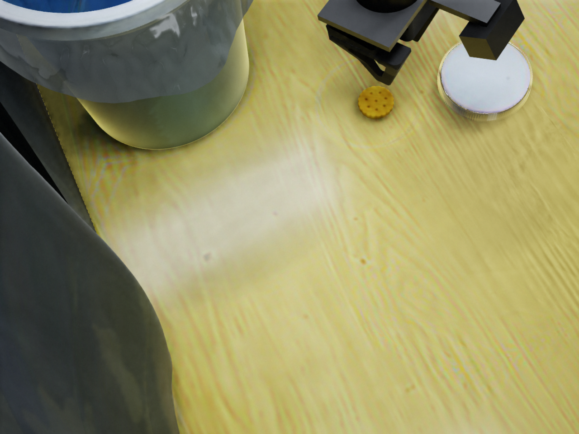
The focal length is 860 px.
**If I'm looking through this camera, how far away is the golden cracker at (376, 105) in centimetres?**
about 81.5 centimetres

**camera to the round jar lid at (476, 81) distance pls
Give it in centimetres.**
about 80.7 centimetres

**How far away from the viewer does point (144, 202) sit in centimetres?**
about 80.5 centimetres

